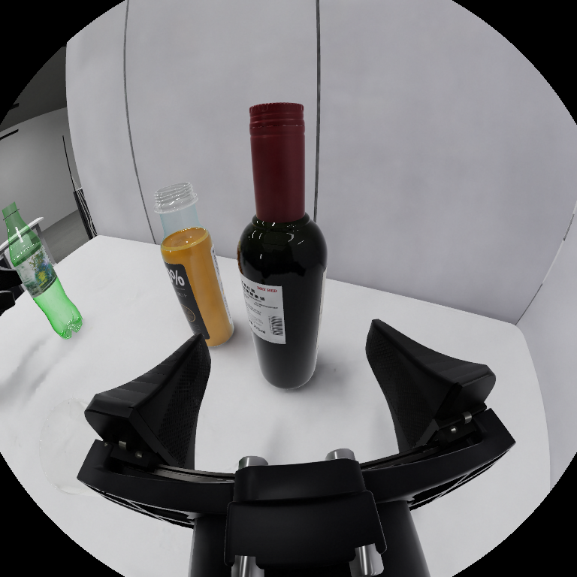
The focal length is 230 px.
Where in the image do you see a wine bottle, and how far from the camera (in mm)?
(275,284), 131 mm

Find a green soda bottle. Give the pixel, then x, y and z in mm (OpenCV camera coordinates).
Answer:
(56, 307), at (-366, 30, 227)

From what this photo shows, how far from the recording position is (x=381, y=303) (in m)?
0.317

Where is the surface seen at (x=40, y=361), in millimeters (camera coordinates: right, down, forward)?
(-426, 125, 210)

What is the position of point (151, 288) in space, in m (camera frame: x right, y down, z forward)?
(-0.245, 0.001, 0.357)

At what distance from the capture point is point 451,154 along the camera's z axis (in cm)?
18.8

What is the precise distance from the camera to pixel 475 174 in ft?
0.614

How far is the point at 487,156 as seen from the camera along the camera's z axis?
16.6 cm

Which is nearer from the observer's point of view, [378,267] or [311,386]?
[311,386]

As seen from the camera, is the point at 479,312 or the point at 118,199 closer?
the point at 479,312

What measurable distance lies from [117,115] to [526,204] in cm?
75.4

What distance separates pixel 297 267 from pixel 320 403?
0.152 metres

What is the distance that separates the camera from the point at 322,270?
141 millimetres

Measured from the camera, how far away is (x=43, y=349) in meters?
0.229

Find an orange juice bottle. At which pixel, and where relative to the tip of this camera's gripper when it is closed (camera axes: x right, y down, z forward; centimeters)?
(185, 263), offset (-9.1, -5.1, 6.8)

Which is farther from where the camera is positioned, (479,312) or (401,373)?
(479,312)

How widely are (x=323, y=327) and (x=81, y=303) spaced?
1.521 feet

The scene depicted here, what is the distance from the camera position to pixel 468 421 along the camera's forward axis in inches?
1.99

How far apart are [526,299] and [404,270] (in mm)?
245

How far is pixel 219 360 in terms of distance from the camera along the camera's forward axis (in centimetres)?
24.9
